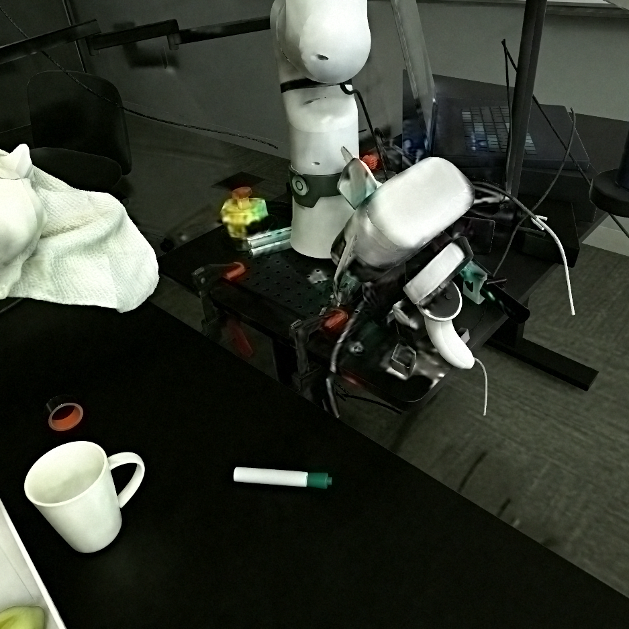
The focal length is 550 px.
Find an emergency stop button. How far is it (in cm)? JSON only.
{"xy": [246, 215], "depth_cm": 104.8}
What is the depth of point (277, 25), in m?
0.767
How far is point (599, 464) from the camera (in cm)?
153.6
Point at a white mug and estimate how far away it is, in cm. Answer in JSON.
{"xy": [78, 478], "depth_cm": 63.8}
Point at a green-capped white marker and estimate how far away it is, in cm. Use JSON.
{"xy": [283, 476], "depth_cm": 67.1}
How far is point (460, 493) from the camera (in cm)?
149.1
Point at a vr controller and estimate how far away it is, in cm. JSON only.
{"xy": [436, 297], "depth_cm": 70.3}
